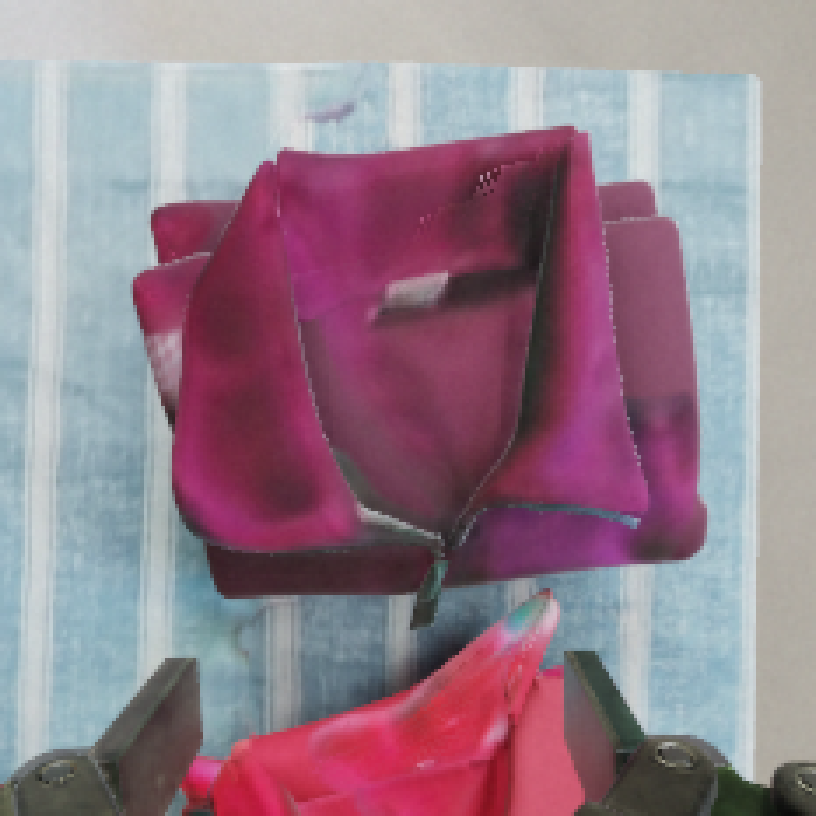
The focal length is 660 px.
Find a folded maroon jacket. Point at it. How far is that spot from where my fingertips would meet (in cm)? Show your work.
Where the fingertips would meet: at (384, 675), depth ≈ 15.7 cm
Folded maroon jacket: at (478, 330), depth ≈ 29.3 cm
Ahead = object depth − fingertip depth = 29.3 − 15.7 = 13.6 cm
Right of the fingertips ≈ 3.5 cm
Down from the fingertips ≈ -10.0 cm
Total distance = √(ahead² + right² + down²) = √(13.6² + 3.5² + (-10.0)²) = 17.2 cm
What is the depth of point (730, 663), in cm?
42.2
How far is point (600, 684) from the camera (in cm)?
12.8
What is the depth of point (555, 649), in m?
0.421
